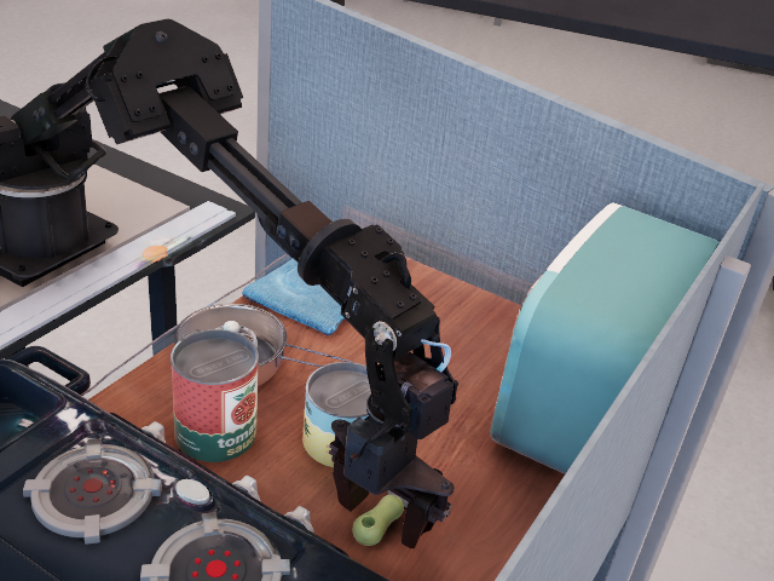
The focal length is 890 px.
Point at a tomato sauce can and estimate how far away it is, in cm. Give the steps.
Pixel: (223, 398)
Opposite edges: (214, 329), (214, 462)
Size in the image = 462 - 329 = 133 px
Physical size ~ 10.3 cm
Depth = focal length * physical size / size in the image = 890 * 10.3 / 133 = 68.9 cm
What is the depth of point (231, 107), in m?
0.666
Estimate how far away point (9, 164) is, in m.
0.817
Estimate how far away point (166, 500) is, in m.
0.611
